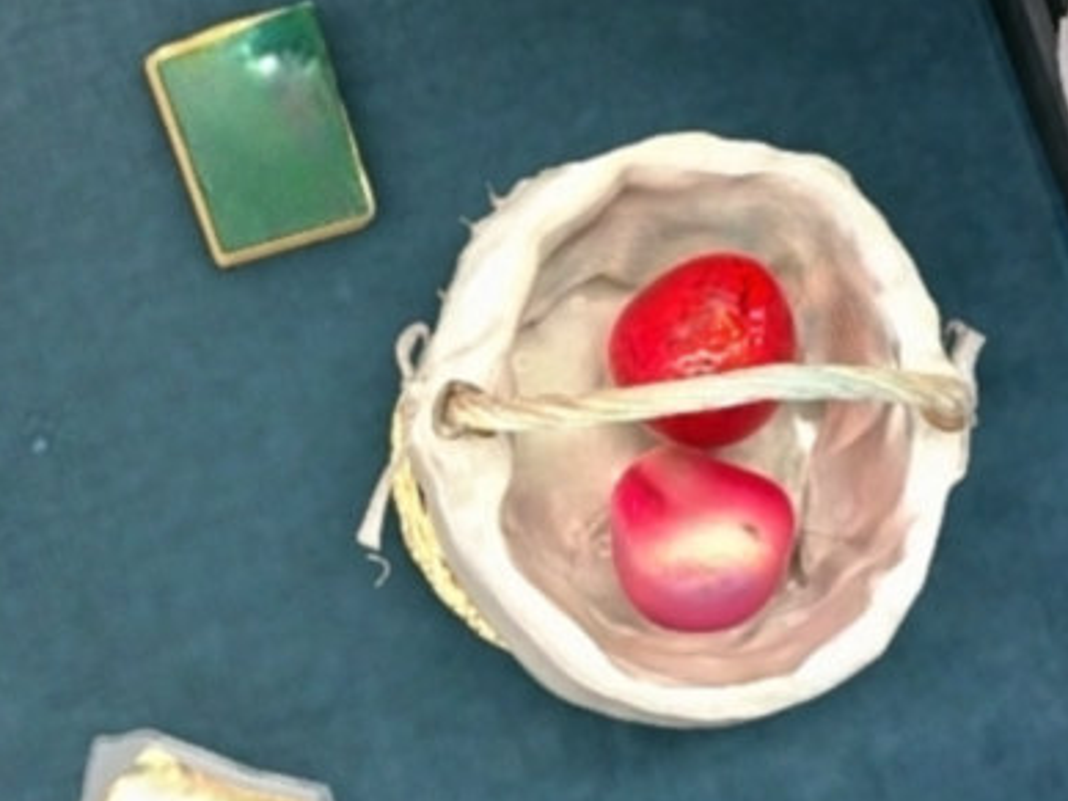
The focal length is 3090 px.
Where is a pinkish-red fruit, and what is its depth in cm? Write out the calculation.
Pixel: (697, 543)
Endpoints: (611, 512), (781, 578)
Apparent size = √((781 - 611)² + (578 - 512)²) = 182 px
Real size ≈ 7.3 cm
Depth = focal length × real size / apparent size = 3090 × 7.3 / 182 = 123.9 cm
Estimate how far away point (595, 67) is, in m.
1.350
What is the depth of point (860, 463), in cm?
124.7
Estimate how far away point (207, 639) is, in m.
1.287
